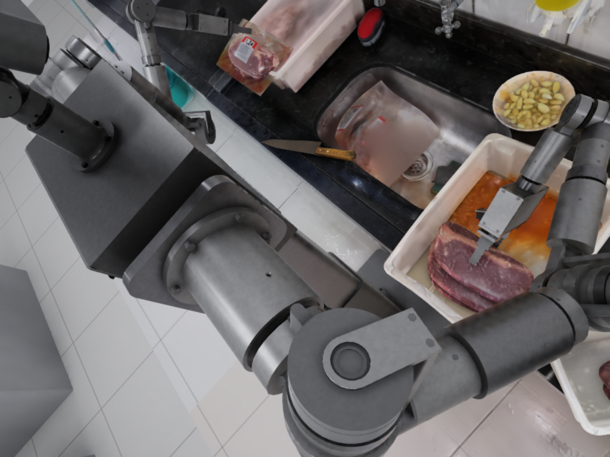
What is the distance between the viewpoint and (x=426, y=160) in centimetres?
122.8

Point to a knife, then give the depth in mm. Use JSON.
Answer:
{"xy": [301, 145], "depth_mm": 1179}

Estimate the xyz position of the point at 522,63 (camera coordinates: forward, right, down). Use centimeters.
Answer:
(97.0, 55.1, -41.7)

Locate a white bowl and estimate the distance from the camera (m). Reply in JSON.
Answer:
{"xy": [543, 76], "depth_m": 0.905}

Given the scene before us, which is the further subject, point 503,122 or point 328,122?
point 328,122

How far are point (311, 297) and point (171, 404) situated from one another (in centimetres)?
206.3

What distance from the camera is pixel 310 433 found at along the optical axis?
28.4cm

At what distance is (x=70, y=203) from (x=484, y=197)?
828mm

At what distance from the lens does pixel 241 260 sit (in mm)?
389

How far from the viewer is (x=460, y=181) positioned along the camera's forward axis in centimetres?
84.5

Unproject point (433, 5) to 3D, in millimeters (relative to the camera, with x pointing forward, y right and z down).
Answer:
(1041, 350, -606)

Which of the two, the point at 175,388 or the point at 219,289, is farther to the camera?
the point at 175,388

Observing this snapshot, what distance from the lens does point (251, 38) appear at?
4.075 feet

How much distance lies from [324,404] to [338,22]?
121.4cm

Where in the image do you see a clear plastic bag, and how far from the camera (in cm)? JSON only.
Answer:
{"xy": [393, 140], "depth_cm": 122.6}

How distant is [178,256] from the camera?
1.321ft

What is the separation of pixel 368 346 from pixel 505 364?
205 millimetres

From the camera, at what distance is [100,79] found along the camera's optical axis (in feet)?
1.70

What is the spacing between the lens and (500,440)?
4.778 feet

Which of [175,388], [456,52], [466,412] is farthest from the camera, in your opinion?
[175,388]
